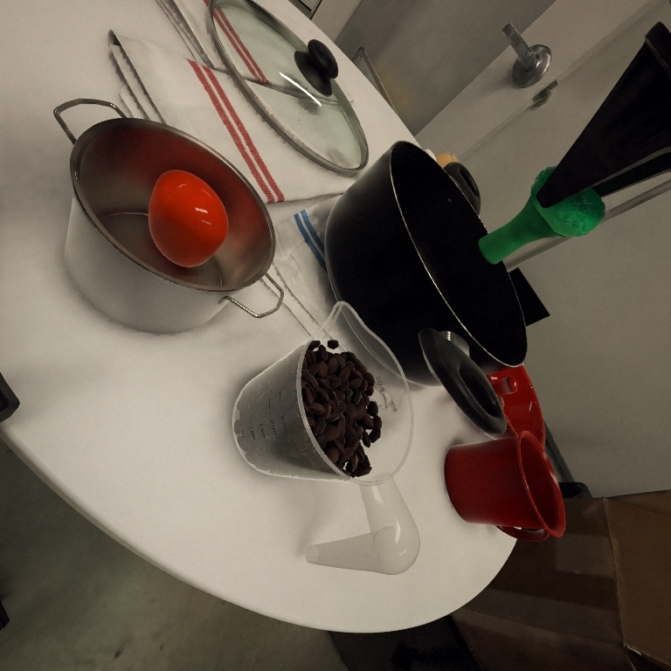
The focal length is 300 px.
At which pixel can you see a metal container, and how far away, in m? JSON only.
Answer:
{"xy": [120, 255], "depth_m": 0.122}

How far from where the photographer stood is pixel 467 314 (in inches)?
15.92

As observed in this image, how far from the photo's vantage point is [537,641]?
0.442m

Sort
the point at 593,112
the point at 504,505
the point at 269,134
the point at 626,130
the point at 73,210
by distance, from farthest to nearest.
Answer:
the point at 593,112 → the point at 269,134 → the point at 504,505 → the point at 626,130 → the point at 73,210

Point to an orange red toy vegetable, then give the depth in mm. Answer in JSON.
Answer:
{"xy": [178, 235], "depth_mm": 168}

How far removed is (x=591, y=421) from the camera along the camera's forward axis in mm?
1006

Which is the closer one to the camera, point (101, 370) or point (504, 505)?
point (101, 370)

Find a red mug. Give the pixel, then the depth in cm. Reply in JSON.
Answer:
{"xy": [500, 498], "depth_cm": 27.1}

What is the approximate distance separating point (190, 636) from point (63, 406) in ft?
2.757

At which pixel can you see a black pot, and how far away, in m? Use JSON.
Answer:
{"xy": [453, 321], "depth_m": 0.212}

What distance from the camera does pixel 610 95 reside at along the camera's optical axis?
0.481 ft

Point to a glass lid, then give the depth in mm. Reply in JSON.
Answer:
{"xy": [263, 40], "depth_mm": 327}

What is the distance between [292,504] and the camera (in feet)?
0.639

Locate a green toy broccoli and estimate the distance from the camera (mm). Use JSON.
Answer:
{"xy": [500, 241], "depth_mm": 229}

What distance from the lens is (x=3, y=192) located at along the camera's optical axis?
0.502 ft

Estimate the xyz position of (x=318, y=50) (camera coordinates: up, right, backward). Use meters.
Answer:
(0.331, -0.020, -0.345)

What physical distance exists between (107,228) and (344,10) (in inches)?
59.82

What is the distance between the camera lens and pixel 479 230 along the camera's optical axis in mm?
386

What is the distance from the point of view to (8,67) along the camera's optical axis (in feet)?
0.579

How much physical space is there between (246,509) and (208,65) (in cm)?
39.6

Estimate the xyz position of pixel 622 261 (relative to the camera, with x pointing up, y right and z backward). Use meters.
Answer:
(0.221, 0.858, -0.888)

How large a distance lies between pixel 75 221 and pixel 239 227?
0.285ft

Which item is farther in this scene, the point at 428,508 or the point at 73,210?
the point at 428,508
